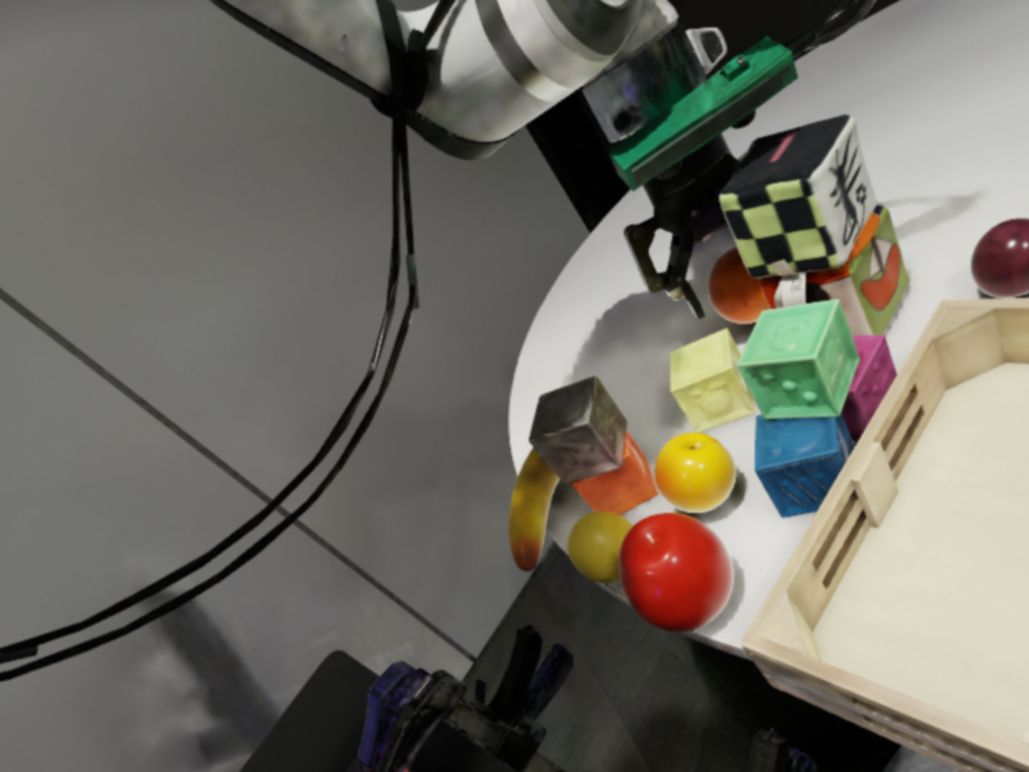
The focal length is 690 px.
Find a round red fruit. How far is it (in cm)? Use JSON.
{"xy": [700, 576], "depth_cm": 43.3}
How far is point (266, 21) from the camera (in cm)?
39.2
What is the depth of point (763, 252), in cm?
52.2
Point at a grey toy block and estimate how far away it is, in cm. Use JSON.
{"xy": [564, 418], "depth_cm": 52.4}
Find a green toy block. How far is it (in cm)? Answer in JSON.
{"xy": [813, 349], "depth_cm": 42.6}
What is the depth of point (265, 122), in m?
1.173
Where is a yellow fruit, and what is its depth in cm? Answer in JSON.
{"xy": [707, 465], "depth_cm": 49.4}
